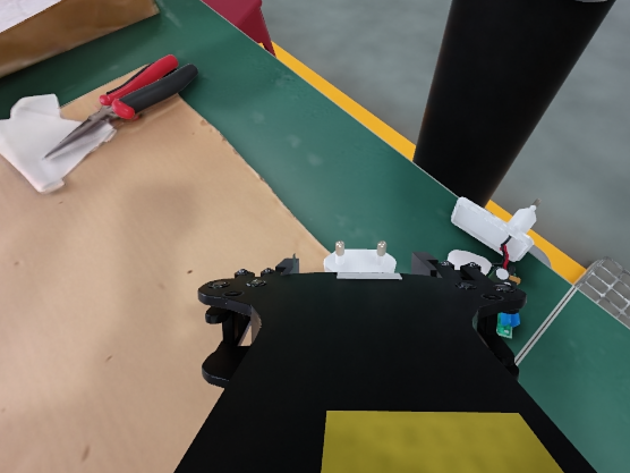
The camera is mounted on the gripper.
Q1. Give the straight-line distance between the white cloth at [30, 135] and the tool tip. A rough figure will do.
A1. Around 14 inches

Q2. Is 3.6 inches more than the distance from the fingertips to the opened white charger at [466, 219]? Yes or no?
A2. No

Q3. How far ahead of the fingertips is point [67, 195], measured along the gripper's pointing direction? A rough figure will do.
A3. Around 5 inches

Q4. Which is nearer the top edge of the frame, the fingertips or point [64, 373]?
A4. The fingertips

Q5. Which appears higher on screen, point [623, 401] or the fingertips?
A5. The fingertips

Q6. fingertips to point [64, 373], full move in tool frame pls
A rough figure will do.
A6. Left by 7 inches / down by 3 inches / forward by 1 inch

